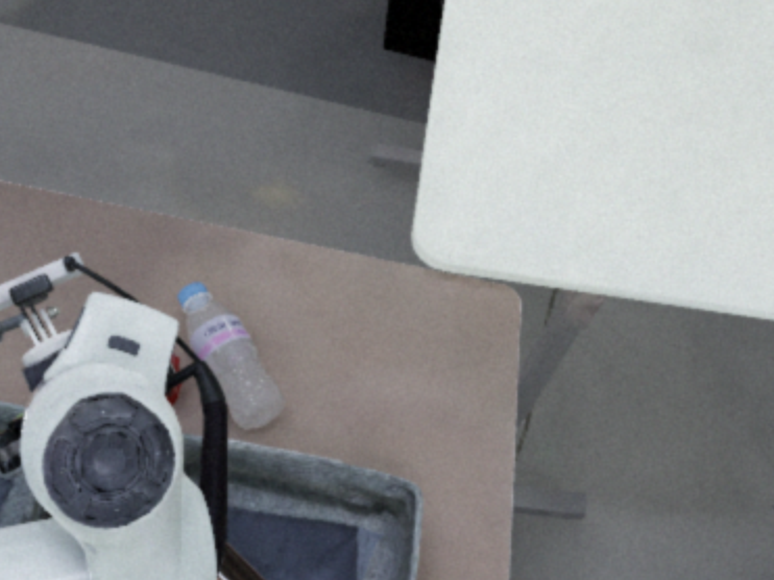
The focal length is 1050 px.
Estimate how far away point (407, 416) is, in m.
1.113
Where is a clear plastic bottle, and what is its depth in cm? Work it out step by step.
Pixel: (265, 399)
Edges: (194, 296), (267, 423)
Size in pixels = √((267 − 194)² + (423 − 296)²) = 146 px
True size ≈ 15.7 cm
Depth = focal length × true size ÷ size in pixels = 1050 × 15.7 ÷ 146 = 112.9 cm
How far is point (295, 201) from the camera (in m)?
2.387
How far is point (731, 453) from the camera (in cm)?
223.1
